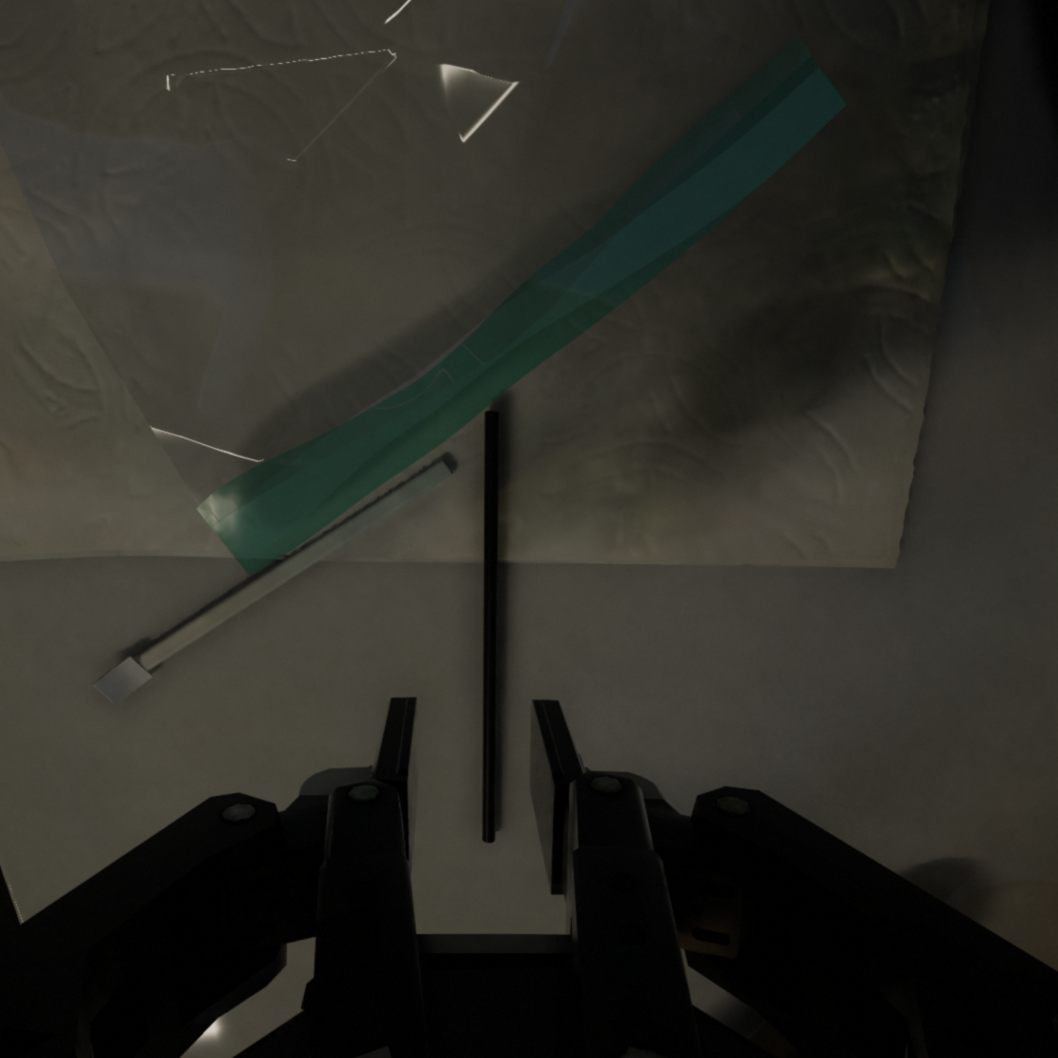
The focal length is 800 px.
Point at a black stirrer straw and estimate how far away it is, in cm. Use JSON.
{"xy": [487, 825], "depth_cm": 22.3}
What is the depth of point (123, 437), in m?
0.203
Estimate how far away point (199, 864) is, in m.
0.111
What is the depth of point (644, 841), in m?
0.114
